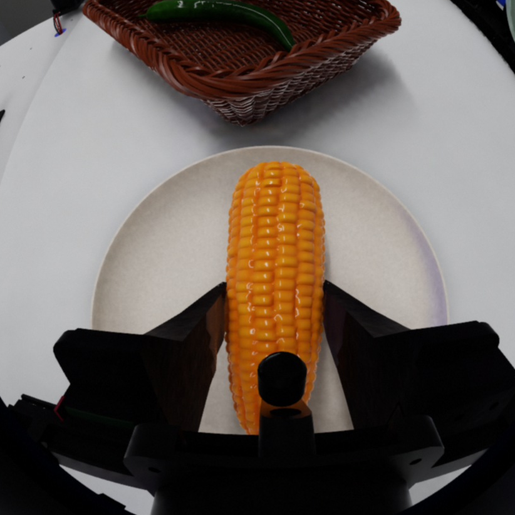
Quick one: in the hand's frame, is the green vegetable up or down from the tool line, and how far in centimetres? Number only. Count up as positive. +19.4
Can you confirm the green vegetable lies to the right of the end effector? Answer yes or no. no
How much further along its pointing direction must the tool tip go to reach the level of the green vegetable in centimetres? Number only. 16.0
